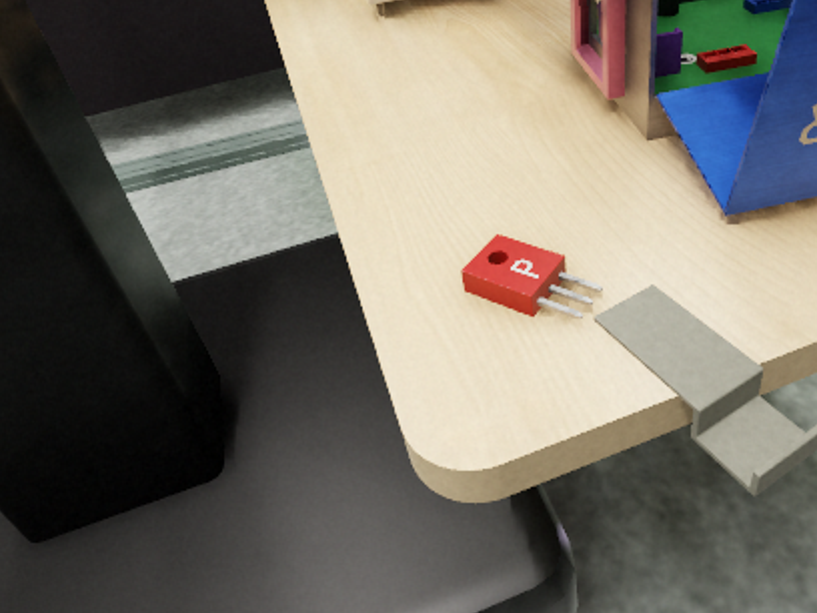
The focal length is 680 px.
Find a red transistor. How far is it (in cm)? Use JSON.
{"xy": [517, 283], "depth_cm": 25.5}
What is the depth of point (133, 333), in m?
0.539
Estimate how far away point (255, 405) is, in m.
0.721
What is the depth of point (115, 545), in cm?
61.0
